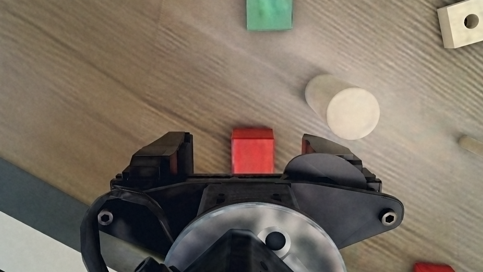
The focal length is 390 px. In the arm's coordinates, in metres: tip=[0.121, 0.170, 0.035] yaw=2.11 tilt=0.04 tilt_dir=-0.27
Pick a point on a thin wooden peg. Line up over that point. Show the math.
Thin wooden peg: pixel (474, 144)
Going straight down, the gripper lands at: (248, 114)
Offset right in the picture ≈ 0.163 m
Offset up in the picture ≈ -0.017 m
Picture right, in the arm's axes = (cos(yaw), sin(yaw)) = (cos(2.11), sin(2.11)) = (-0.513, 0.858)
Picture up, in the arm's axes = (-sin(yaw), cos(yaw)) = (-0.858, -0.513)
Move = offset right × picture right + offset up × picture up = 0.163 × (-0.513, 0.858) + (-0.017) × (-0.858, -0.513) = (-0.069, 0.149) m
Target = tip + move = (0.121, 0.170) + (-0.069, 0.149) = (0.052, 0.319) m
Distance to move = √((-0.069)² + 0.149²) = 0.164 m
Lined up before moving (within 0.02 m)? 0.164 ≥ 0.02, so no
